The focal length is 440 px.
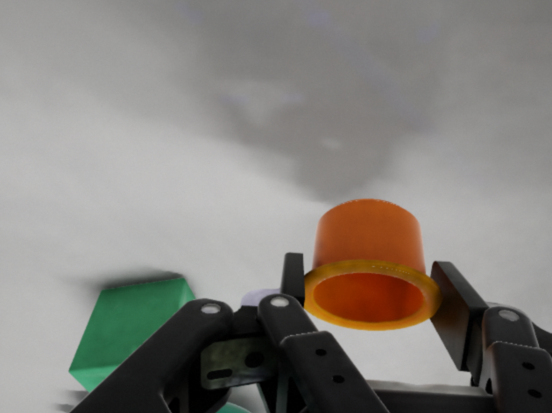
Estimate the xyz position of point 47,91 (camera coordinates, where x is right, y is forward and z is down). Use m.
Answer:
(-0.095, 0.185, -0.048)

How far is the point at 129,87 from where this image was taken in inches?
7.21

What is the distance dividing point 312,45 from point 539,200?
137mm

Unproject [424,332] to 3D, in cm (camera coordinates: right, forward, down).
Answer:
(9.8, 29.2, 8.3)

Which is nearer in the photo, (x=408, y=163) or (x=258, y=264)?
(x=408, y=163)

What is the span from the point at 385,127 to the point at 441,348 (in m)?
0.18

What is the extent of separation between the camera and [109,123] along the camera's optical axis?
0.20 m

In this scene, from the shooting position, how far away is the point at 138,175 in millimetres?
213

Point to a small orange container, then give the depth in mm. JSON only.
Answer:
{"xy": [385, 260], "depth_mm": 146}

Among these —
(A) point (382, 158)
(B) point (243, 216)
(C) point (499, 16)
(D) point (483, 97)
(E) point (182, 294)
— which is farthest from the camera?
(E) point (182, 294)

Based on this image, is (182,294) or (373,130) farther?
(182,294)

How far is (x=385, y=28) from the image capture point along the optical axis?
16.5cm

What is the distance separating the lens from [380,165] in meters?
0.21

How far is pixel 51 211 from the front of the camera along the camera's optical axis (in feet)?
0.75

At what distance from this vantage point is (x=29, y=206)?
228 millimetres

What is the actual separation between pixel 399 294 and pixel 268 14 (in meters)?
0.12

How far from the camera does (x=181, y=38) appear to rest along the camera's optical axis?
0.17 meters

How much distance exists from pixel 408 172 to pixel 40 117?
166 mm
